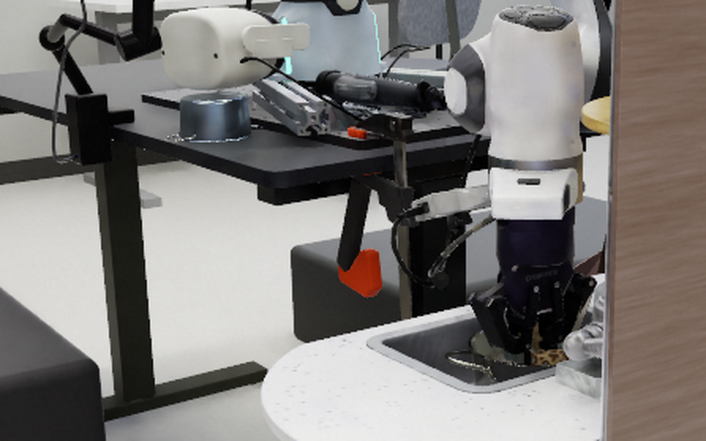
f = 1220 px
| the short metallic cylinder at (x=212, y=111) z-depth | 151 cm |
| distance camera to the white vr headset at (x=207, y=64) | 149 cm |
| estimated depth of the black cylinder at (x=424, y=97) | 154 cm |
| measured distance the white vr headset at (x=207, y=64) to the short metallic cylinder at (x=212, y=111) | 6 cm |
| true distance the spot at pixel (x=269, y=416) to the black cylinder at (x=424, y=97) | 63 cm |
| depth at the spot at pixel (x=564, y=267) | 118 cm |
